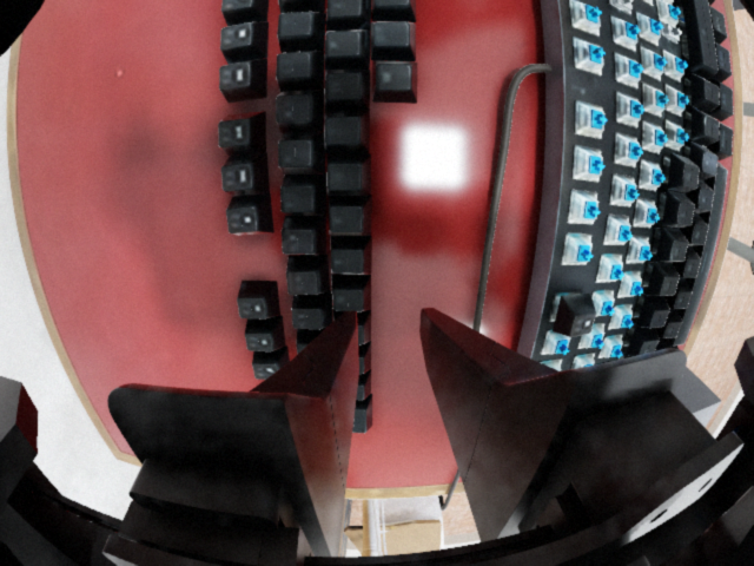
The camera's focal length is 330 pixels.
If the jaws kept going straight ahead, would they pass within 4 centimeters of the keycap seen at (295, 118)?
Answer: no
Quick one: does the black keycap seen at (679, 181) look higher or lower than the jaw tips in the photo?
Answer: higher
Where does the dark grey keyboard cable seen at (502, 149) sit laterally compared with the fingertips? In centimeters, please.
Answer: 5.0 centimeters to the right
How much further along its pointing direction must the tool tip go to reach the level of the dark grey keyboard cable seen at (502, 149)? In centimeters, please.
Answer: approx. 3.5 centimeters
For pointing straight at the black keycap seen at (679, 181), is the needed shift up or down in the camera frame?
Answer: up
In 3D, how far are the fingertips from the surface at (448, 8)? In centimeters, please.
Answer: approx. 13.3 centimeters
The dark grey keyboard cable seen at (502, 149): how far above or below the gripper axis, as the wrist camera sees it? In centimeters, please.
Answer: 5.9 centimeters up
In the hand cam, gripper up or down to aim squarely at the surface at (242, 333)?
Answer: down
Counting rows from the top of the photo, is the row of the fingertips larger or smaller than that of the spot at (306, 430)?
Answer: smaller
